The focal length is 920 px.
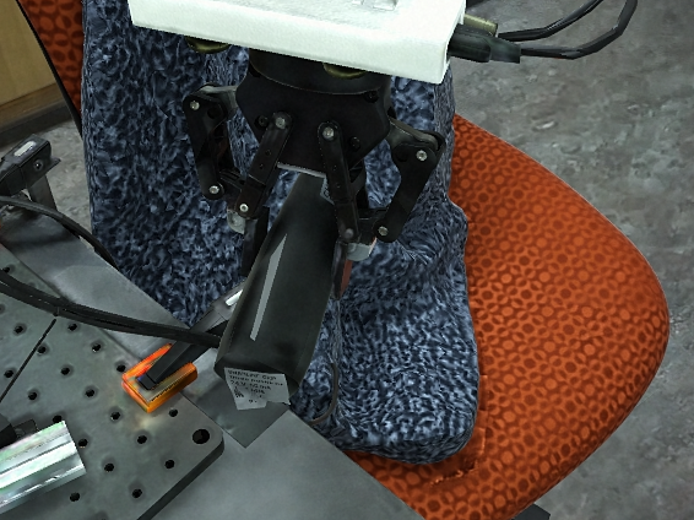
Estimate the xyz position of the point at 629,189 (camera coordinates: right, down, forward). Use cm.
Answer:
(55.6, -13.9, 179.5)

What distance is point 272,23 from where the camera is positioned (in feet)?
1.181

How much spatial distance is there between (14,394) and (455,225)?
54.2 cm

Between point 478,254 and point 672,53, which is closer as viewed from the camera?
point 478,254

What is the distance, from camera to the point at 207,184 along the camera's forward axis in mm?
499

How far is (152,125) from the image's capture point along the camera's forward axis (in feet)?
2.689

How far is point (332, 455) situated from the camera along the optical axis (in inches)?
22.52

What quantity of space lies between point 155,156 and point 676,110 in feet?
4.735

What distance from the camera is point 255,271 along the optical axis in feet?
1.623

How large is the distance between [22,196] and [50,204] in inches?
0.94

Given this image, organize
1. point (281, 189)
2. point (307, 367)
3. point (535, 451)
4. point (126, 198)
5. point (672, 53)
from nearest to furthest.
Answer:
point (307, 367) < point (281, 189) < point (126, 198) < point (535, 451) < point (672, 53)

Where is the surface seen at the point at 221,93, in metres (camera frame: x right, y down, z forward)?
(-0.066, -0.087, 0.481)

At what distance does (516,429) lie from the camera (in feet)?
2.925

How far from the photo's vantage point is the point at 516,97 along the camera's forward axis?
197.8 centimetres

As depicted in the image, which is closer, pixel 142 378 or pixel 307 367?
pixel 307 367

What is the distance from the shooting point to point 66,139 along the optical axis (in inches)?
73.63

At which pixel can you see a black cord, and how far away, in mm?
(70, 221), 688 mm

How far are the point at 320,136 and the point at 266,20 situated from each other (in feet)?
0.367
